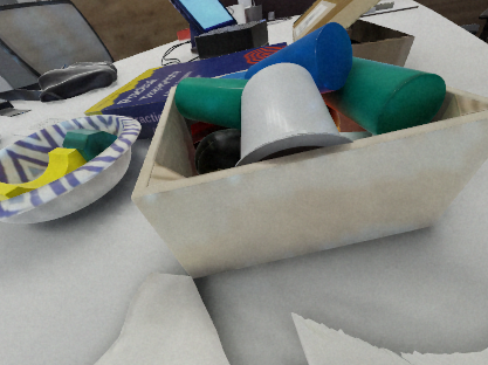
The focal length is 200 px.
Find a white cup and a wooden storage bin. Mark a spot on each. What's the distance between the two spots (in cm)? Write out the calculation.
White cup: at (273, 128), depth ≈ 7.1 cm
Wooden storage bin: at (272, 198), depth ≈ 7.4 cm
Gap across the image ≈ 2.5 cm
Depth gap = 7.4 − 7.1 = 0.3 cm
Distance = √(gap across the image² + depth gap²) = √(2.5² + 0.3²) = 2.5 cm
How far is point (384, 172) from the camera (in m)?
0.073
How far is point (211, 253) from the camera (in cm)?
9.2
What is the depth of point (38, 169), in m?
0.206
